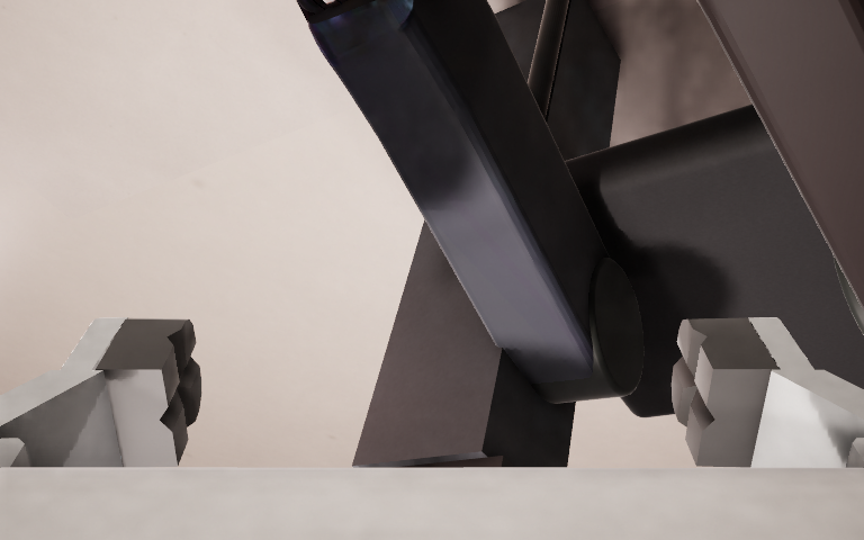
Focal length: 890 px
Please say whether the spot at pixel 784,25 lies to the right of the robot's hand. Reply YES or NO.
YES
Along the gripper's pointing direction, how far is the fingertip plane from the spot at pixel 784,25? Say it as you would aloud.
three hundred ninety-seven millimetres
